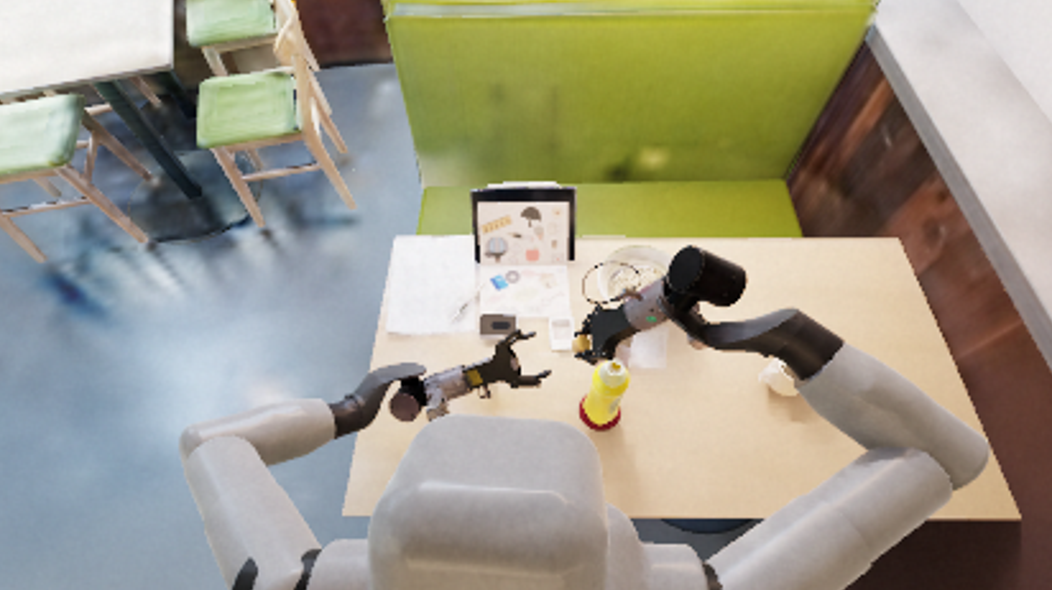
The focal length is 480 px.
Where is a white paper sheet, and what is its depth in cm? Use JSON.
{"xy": [427, 264], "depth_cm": 120.6}
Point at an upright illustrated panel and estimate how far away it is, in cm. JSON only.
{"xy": [506, 223], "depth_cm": 116.7}
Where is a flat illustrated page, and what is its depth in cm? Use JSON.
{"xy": [542, 297], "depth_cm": 116.5}
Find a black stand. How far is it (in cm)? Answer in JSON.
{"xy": [491, 190], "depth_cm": 113.6}
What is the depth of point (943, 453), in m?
0.505
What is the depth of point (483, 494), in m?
0.280
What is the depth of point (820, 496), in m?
0.505
